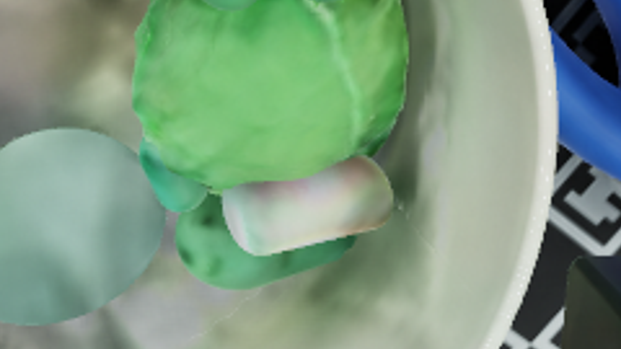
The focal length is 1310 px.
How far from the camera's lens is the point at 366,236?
0.215 meters

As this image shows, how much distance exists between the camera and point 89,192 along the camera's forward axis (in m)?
0.213

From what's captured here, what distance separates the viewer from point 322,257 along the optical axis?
21.4 cm

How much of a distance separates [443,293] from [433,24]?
1.60 inches

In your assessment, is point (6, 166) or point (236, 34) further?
point (6, 166)

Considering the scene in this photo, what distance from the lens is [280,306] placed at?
223 millimetres

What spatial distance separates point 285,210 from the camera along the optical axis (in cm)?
19.0

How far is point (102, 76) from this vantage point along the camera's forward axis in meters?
0.210

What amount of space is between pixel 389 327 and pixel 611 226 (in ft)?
0.211

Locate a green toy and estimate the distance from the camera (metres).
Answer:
[293,6], 0.178 metres

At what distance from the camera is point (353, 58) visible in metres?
0.183

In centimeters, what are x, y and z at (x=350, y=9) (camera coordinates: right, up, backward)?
(0.5, 2.3, -18.1)

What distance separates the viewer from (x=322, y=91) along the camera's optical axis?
0.599ft

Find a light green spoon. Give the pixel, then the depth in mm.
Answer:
[24, 262], 207 mm

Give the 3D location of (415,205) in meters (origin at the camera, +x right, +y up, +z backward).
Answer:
(0.016, -0.005, -0.204)

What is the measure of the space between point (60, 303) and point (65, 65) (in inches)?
1.53
